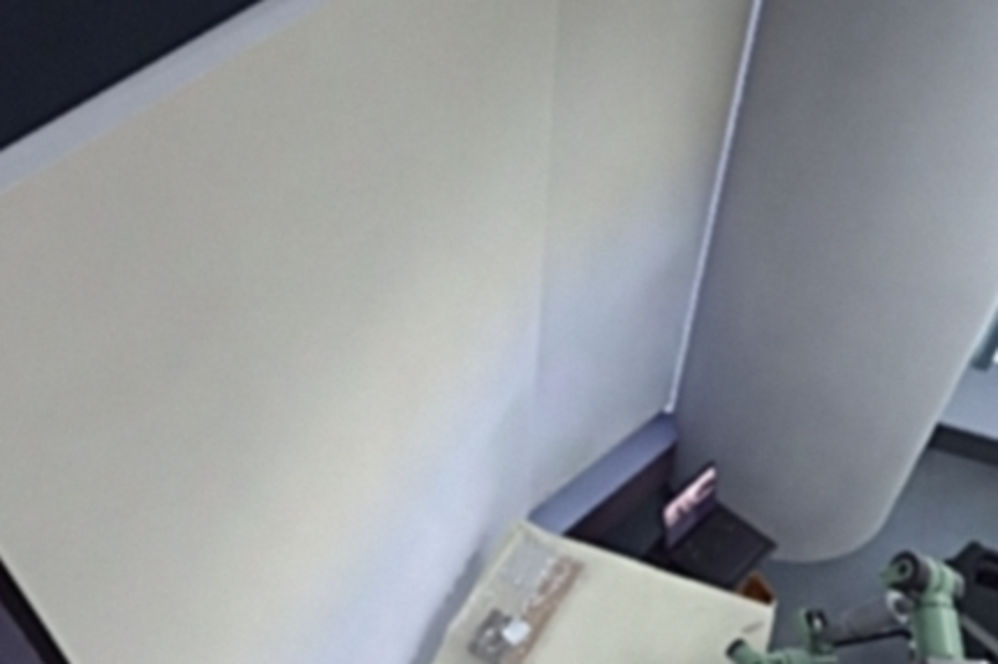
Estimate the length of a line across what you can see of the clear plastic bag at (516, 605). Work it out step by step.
Real span ~ 21.4 cm
Edge pixels: (481, 583), (551, 628)
Apparent span = sqrt((551 - 481)**2 + (628 - 583)**2) = 83 px
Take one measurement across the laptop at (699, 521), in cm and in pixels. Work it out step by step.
Real span ~ 33.1 cm
Edge pixels: (674, 492), (739, 568)
Apparent span = sqrt((739 - 674)**2 + (568 - 492)**2) = 100 px
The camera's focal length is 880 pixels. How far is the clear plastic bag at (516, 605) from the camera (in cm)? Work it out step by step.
Distance = focal length * real span / apparent span = 880 * 21.4 / 83 = 226.9 cm
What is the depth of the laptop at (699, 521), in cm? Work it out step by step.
Distance = focal length * real span / apparent span = 880 * 33.1 / 100 = 291.3 cm
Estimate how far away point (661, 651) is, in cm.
227.6
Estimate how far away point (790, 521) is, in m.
3.273
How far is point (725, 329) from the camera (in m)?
2.931
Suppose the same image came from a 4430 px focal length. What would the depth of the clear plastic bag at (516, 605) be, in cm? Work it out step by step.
Distance = focal length * real span / apparent span = 4430 * 21.4 / 83 = 1142.2 cm
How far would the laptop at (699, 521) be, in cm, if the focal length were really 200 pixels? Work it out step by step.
Distance = focal length * real span / apparent span = 200 * 33.1 / 100 = 66.2 cm
